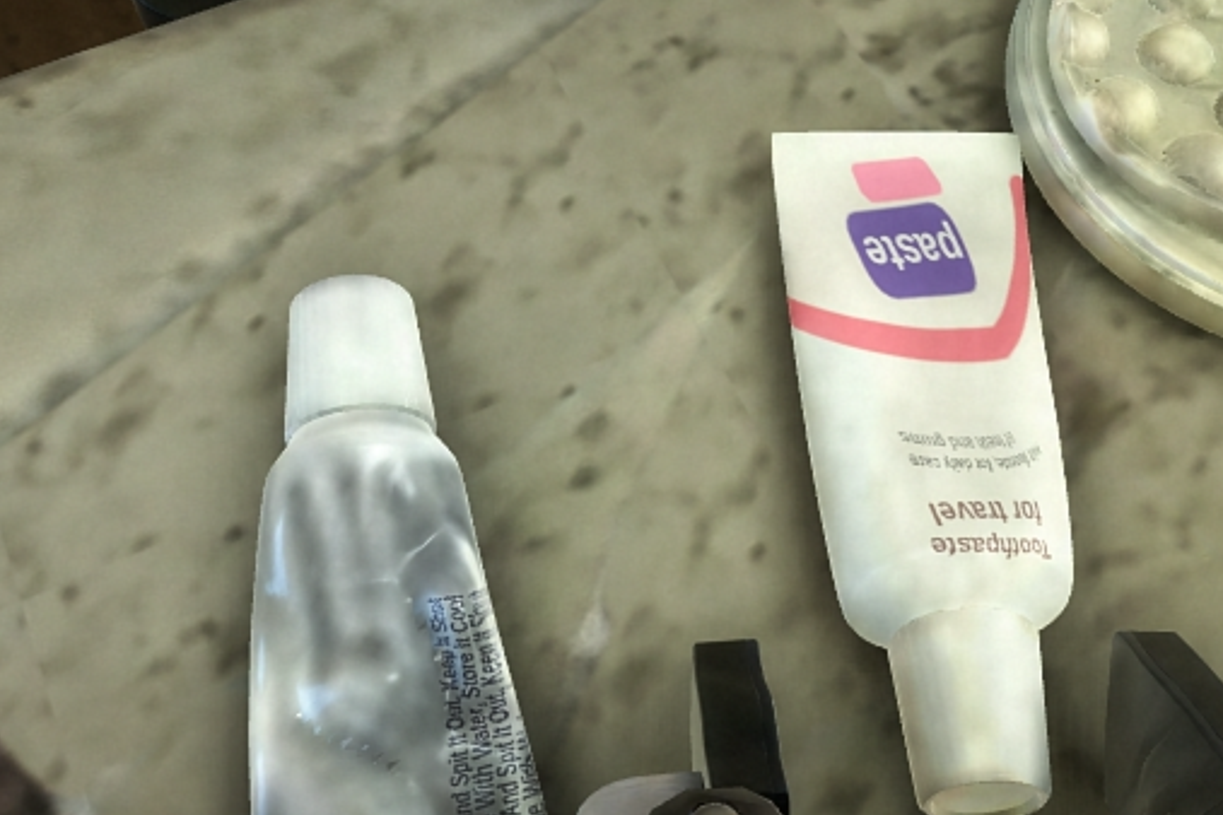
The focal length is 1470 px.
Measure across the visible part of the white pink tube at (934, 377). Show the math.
Real size ~ 3.2 cm
Opposite edges: (800, 396), (1046, 363)
Apparent size = sqrt((1046 - 800)**2 + (396 - 363)**2) = 248 px
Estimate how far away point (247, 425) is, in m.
0.20
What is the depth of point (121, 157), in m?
0.22
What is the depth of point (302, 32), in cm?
23.0
